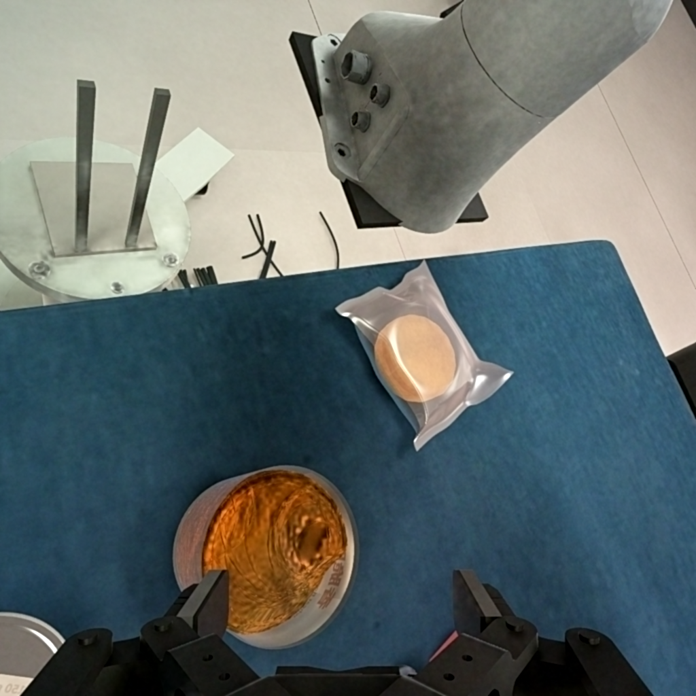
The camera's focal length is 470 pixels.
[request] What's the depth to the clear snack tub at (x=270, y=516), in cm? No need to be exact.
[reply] 23 centimeters
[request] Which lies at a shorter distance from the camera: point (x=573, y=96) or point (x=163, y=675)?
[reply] point (x=163, y=675)
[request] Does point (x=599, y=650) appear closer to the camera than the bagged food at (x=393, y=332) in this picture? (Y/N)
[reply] Y
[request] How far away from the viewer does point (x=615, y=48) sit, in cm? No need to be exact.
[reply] 29 centimeters
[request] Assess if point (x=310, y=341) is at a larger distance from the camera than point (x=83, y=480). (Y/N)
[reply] Y
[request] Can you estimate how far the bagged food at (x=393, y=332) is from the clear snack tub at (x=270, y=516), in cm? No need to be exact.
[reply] 17 centimeters
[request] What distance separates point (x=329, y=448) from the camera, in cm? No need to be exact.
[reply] 33 centimeters
